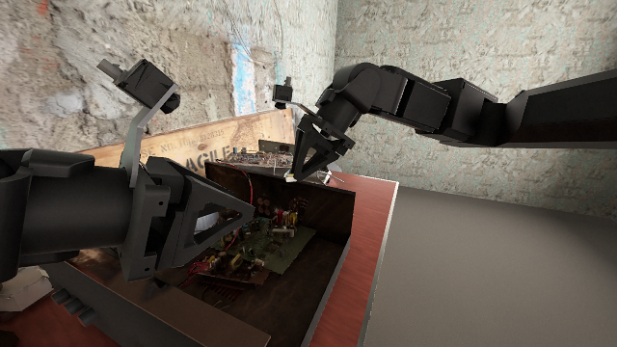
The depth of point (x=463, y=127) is 432 millimeters.
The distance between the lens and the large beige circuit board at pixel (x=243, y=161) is 747 millimeters.
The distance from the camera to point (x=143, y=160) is 686 millimeters.
